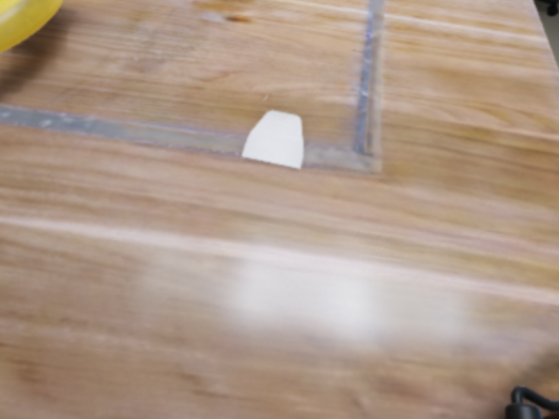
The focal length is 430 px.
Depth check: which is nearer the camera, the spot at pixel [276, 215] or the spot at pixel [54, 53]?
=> the spot at pixel [276, 215]
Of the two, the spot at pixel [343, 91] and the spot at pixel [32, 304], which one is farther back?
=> the spot at pixel [343, 91]
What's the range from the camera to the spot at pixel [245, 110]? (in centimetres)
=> roughly 41 cm
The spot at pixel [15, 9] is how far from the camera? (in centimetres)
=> roughly 38 cm
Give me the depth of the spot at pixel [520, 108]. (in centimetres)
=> roughly 41 cm
